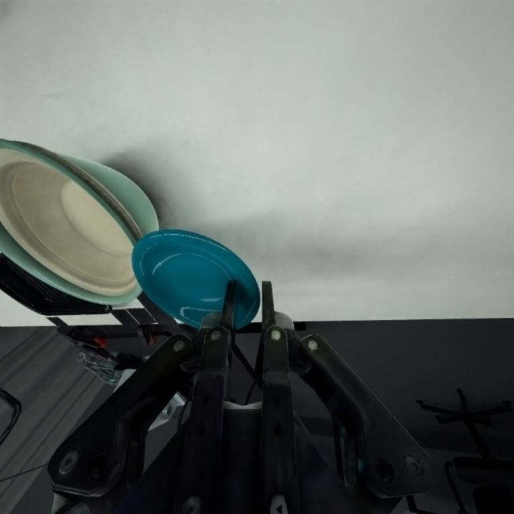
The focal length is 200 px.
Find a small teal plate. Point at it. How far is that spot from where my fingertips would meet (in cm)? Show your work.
Where the fingertips would meet: pixel (248, 290), depth ≈ 14.6 cm
Small teal plate: pixel (193, 286), depth ≈ 15.8 cm
Forward = object depth − fingertip depth = 15.8 − 14.6 = 1.2 cm
Right of the fingertips ≈ -4.6 cm
Down from the fingertips ≈ 0.0 cm
Distance = √(forward² + right² + down²) = √(1.2² + (-4.6)² + 0.0²) = 4.8 cm
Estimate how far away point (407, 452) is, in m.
0.068
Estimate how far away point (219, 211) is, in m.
0.227
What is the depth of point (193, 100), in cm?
17.0
